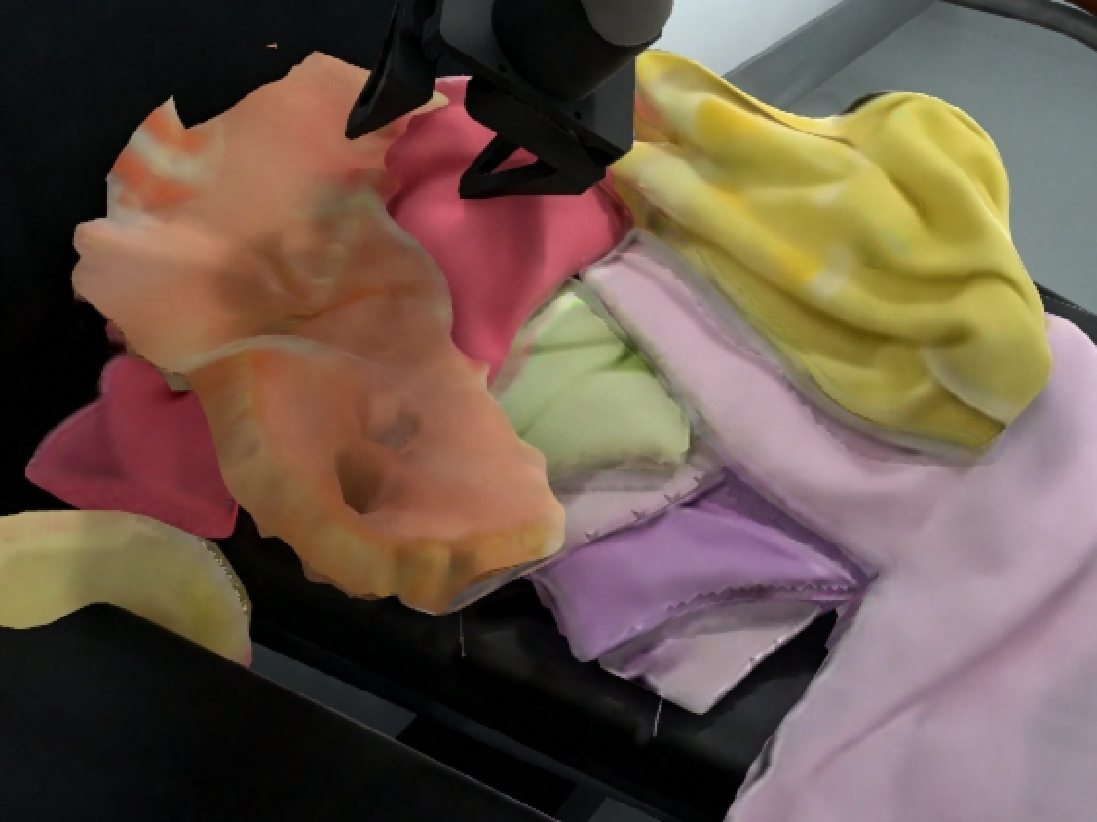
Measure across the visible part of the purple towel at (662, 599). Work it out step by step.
Physical size ≈ 10.7 cm
Opposite edges: (571, 649), (802, 525)
Size in pixels = √((802 - 571)² + (649 - 525)²) = 262 px
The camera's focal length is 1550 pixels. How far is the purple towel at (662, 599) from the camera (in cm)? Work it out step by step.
Depth = focal length · physical size / size in pixels = 1550 · 10.7 / 262 = 63.3 cm
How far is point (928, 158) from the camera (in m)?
0.71
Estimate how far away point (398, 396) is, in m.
0.61
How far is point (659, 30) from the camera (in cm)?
62.5
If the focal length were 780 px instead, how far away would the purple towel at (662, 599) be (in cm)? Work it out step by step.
Depth = focal length · physical size / size in pixels = 780 · 10.7 / 262 = 31.9 cm
